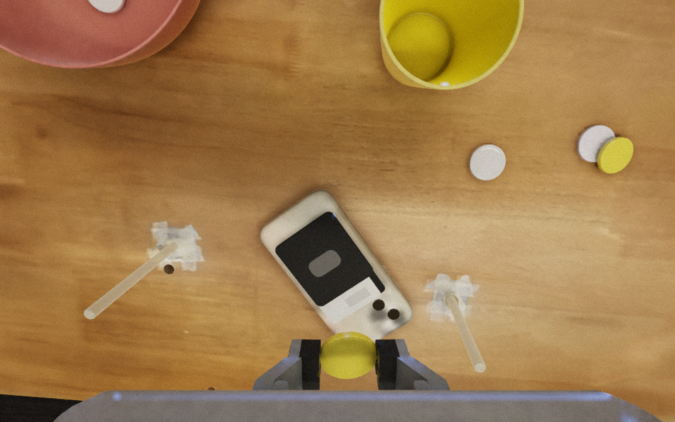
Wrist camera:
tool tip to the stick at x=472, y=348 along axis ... 4.9cm
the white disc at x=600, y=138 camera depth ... 27.4cm
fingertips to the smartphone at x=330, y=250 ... 11.7cm
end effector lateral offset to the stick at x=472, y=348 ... 8.6cm right
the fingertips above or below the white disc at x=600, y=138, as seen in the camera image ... below
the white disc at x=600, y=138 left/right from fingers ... 20.6cm right
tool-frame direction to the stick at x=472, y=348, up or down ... down
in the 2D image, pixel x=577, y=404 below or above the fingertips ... below
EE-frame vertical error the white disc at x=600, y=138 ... 10.8cm up
